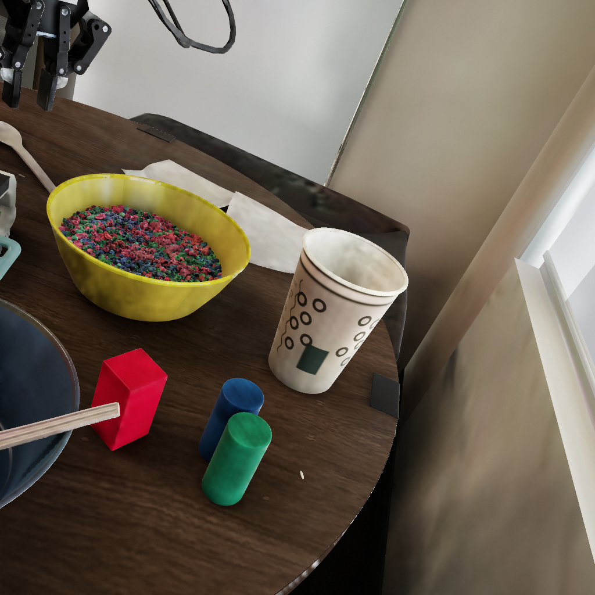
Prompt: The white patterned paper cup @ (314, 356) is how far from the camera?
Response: Roughly 466 millimetres from the viewpoint.

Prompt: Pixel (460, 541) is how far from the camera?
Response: Roughly 1152 millimetres from the viewpoint.

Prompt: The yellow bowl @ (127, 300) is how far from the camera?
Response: Roughly 451 millimetres from the viewpoint.

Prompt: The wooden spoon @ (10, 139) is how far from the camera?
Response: Roughly 655 millimetres from the viewpoint.

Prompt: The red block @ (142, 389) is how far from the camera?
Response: Roughly 354 millimetres from the viewpoint.

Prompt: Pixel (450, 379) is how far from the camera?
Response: Roughly 1670 millimetres from the viewpoint.

